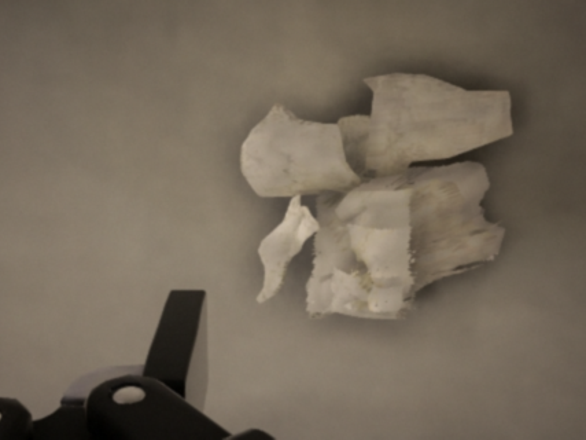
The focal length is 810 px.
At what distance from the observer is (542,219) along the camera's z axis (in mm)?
222

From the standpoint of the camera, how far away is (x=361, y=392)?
246 mm

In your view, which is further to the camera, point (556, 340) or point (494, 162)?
point (556, 340)

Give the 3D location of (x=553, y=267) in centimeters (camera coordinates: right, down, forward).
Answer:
(7.3, 1.3, 22.8)

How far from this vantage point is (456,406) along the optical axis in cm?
24.9

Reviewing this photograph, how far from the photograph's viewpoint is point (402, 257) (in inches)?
7.83

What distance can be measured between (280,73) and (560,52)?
0.07 metres

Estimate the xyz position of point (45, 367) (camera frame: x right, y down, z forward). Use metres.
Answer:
(-0.075, 0.045, 0.242)

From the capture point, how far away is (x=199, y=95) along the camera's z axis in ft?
0.68

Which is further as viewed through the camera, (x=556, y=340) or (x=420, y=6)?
(x=556, y=340)

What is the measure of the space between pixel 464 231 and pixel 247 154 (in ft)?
0.21

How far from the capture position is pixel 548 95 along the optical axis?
0.21 m

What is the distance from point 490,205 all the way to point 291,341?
0.228ft

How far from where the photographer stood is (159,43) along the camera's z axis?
201 mm

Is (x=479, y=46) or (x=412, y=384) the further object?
(x=412, y=384)

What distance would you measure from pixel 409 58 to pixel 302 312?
7.9 cm

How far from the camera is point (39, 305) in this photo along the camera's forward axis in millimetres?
233
